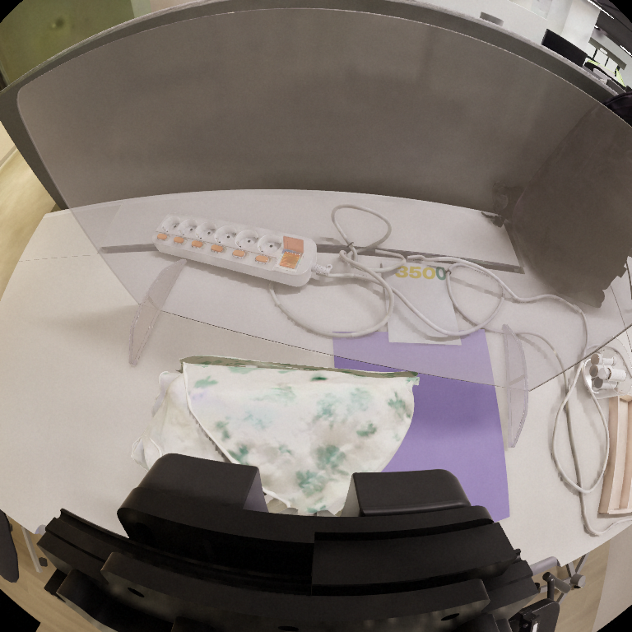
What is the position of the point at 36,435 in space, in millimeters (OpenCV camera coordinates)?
(-511, 219, 339)

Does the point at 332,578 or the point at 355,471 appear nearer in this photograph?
the point at 332,578

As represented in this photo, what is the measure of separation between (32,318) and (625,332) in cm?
141.0

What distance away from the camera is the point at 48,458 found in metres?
0.325

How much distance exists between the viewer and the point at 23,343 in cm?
41.4

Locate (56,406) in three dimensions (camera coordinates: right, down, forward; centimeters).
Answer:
(-46.2, 16.0, 36.9)

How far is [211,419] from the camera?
120 millimetres

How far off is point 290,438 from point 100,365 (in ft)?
1.496

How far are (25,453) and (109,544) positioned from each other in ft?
2.050

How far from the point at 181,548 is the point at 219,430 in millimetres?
88

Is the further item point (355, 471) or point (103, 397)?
point (103, 397)

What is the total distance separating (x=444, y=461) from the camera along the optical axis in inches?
14.18

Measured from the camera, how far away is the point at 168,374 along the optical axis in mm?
142

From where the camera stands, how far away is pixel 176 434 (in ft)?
0.390

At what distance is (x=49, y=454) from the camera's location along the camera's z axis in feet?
1.078

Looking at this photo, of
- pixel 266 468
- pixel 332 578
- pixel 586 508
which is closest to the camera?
pixel 332 578

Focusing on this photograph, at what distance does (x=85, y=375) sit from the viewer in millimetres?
398

